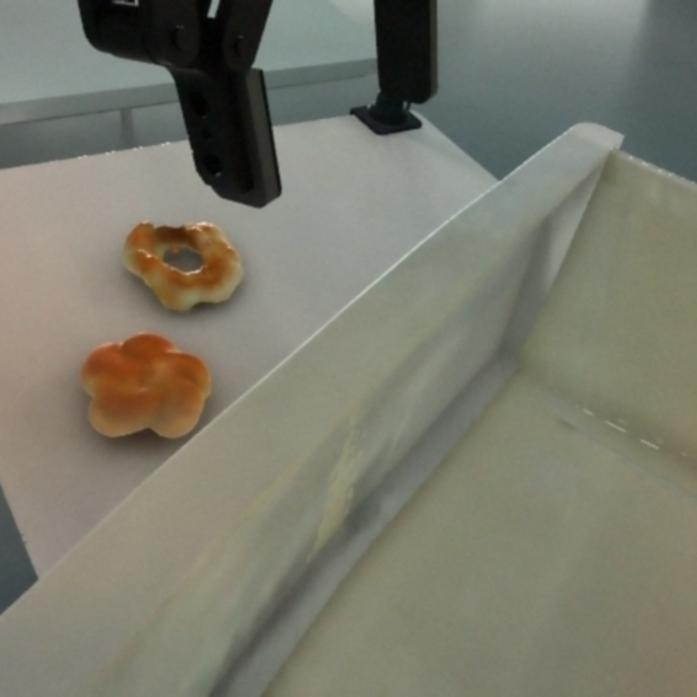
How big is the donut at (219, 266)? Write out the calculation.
Physical size: about 9.9 cm
Edges: (124, 266), (242, 266)
Size in the image = 242 - 124 = 118 px
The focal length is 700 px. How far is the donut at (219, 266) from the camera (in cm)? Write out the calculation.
Distance = focal length * physical size / size in the image = 700 * 9.9 / 118 = 58.7 cm
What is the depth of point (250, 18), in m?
0.17
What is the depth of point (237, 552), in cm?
20.9
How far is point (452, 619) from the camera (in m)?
0.30
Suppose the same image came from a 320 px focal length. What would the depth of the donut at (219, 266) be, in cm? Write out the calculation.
Distance = focal length * physical size / size in the image = 320 * 9.9 / 118 = 26.8 cm
